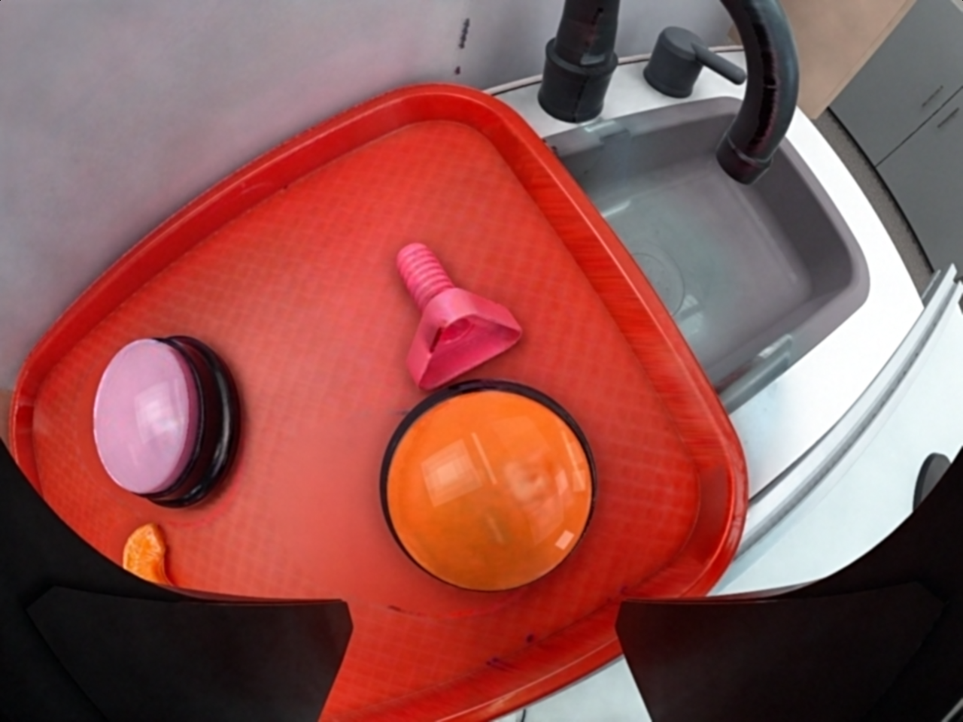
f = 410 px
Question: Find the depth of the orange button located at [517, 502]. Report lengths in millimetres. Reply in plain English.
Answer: The range from the camera to the orange button located at [517, 502] is 127 millimetres.

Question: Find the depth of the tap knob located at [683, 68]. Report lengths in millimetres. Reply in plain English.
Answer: The range from the camera to the tap knob located at [683, 68] is 198 millimetres.

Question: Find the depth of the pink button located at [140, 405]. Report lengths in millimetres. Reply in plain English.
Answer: The range from the camera to the pink button located at [140, 405] is 134 millimetres.

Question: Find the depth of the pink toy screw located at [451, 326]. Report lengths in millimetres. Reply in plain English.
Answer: The range from the camera to the pink toy screw located at [451, 326] is 172 millimetres.

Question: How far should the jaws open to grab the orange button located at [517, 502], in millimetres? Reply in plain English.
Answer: Measured across, the orange button located at [517, 502] comes to 78 millimetres.

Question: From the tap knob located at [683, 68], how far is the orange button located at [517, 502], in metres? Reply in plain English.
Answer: The segment joining the tap knob located at [683, 68] and the orange button located at [517, 502] has a length of 0.271 metres.

